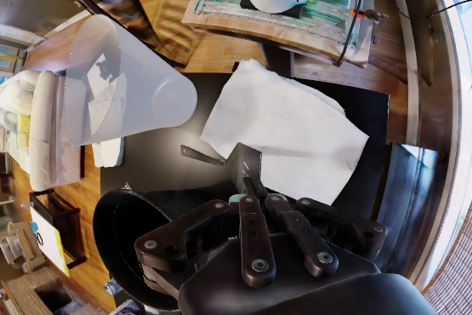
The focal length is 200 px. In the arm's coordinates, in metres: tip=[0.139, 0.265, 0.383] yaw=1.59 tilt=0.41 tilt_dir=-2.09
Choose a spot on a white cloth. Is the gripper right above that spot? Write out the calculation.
White cloth: pixel (251, 100)
Where the gripper would land: (276, 156)
Gap right in the picture ~ -0.066 m
Gap up in the picture ~ 0.138 m
Picture right, in the arm's axes = (cos(yaw), sin(yaw)) = (cos(1.59), sin(1.59)) = (-0.019, 1.000)
Picture up, in the arm's axes = (-sin(yaw), cos(yaw)) = (-1.000, -0.019)
Move = gap right * picture right + gap up * picture up = -0.066 * (-0.019, 1.000) + 0.138 * (-1.000, -0.019) = (-0.137, -0.069) m
Goal = tip + move = (0.139, 0.265) + (-0.137, -0.069) = (0.002, 0.196) m
Distance to move = sqrt((-0.137)**2 + (-0.069)**2) = 0.153 m
Lined up (within 0.02 m)? 0.153 >= 0.02, so no
